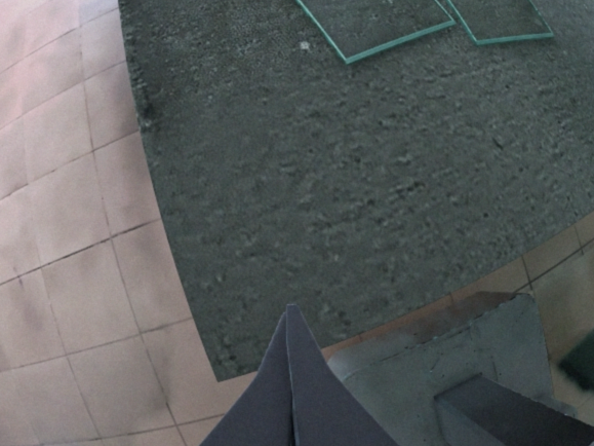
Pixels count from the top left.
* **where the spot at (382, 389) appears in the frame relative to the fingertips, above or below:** below
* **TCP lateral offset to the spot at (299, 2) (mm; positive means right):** 7
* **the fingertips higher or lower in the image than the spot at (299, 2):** lower
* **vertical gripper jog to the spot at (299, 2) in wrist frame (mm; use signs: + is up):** 99
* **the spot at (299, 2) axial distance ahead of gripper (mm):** 186
